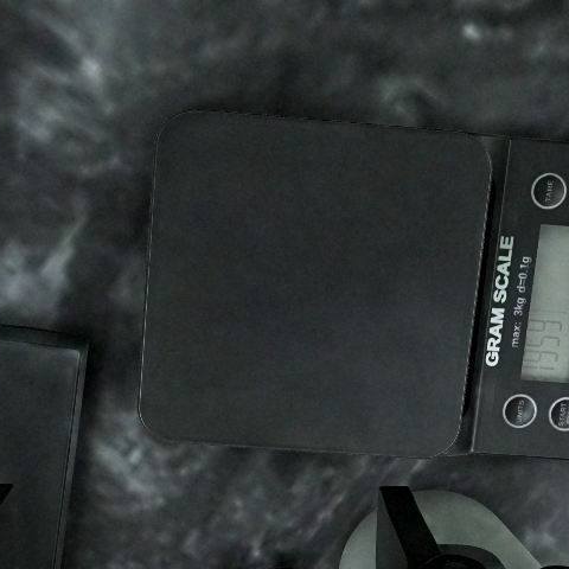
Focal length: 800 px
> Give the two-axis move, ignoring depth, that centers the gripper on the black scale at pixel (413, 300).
Right by 78 mm, up by 36 mm
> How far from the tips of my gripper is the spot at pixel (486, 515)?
Approx. 169 mm
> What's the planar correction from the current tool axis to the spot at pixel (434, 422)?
Right by 88 mm, down by 12 mm
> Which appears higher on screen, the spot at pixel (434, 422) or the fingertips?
The spot at pixel (434, 422)
